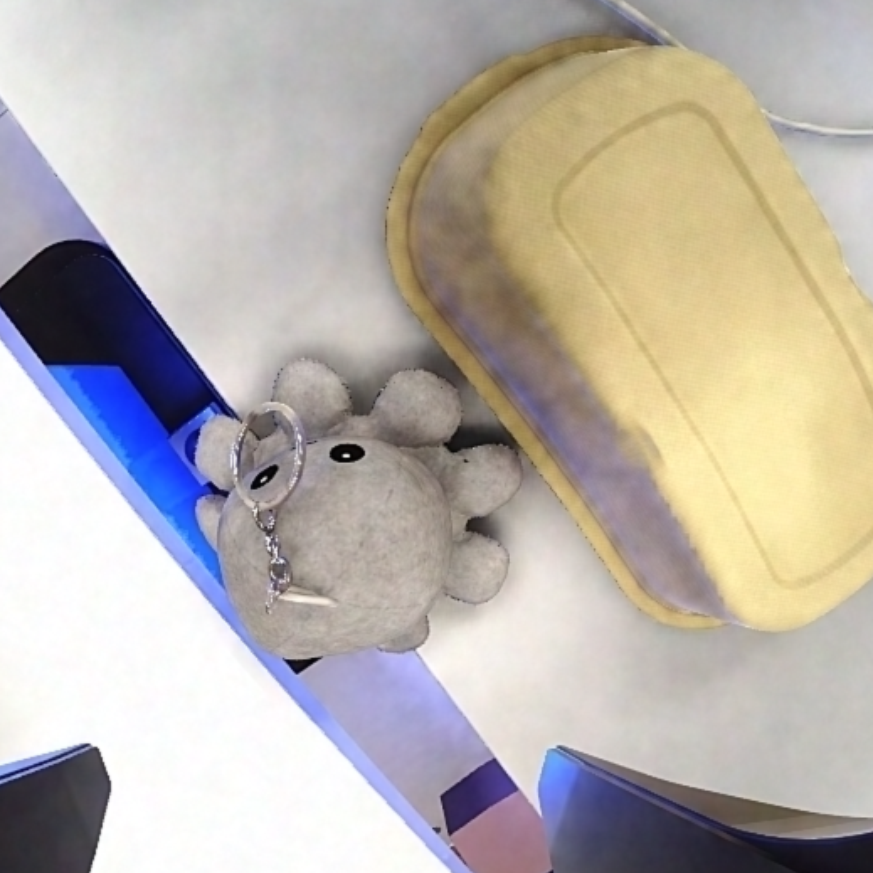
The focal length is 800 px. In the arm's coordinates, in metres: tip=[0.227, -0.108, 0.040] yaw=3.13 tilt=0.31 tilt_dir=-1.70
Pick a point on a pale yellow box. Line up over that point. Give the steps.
Pale yellow box: pixel (596, 330)
Where the gripper would land: (322, 621)
Gap right in the image ≈ 0.062 m
Gap up in the image ≈ 0.069 m
Image right, in the arm's axes = (cos(yaw), sin(yaw)) = (cos(3.13), sin(3.13)) = (-1.000, 0.012)
Image up, in the arm's axes = (-sin(yaw), cos(yaw)) = (-0.012, -1.000)
Move = gap right × image right + gap up × image up = 0.062 × (-1.000, 0.012) + 0.069 × (-0.012, -1.000) = (-0.063, -0.068) m
Goal = tip + move = (0.227, -0.108) + (-0.063, -0.068) = (0.164, -0.176) m
Length of the move = √((-0.063)² + (-0.068)²) = 0.093 m
Lined up before moving (within 0.02 m)? 0.093 ≥ 0.02, so no
